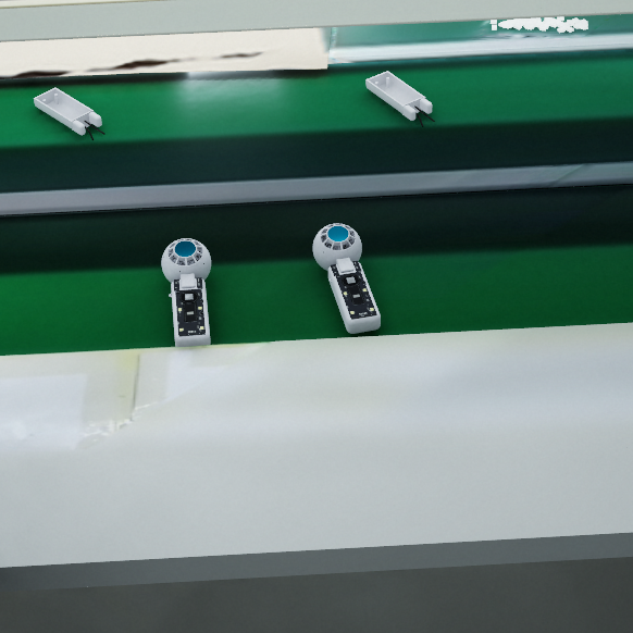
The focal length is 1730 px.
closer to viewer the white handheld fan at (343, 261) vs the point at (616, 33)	the white handheld fan at (343, 261)
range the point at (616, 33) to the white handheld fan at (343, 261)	75 cm
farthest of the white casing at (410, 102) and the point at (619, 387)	the white casing at (410, 102)
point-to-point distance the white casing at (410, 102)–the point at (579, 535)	89 cm
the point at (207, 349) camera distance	218 cm
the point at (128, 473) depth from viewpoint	201 cm
